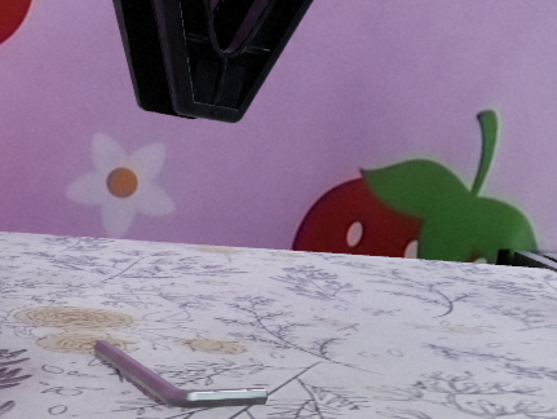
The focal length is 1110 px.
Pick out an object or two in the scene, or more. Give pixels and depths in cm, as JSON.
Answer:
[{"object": "hex key", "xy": [212, 400], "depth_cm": 26.4}]

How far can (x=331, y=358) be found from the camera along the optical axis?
331mm

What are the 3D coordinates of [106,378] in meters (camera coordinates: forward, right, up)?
(0.286, -0.044, -0.044)

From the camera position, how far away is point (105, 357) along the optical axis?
305mm

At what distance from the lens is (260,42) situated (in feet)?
0.80

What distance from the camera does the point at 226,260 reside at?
544 millimetres

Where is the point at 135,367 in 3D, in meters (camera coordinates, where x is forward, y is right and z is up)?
(0.285, -0.037, -0.041)

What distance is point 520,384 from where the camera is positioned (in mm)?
316

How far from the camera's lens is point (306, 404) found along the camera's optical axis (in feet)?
0.90

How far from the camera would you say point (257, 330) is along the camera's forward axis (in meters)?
0.37

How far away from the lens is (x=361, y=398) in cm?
28.5
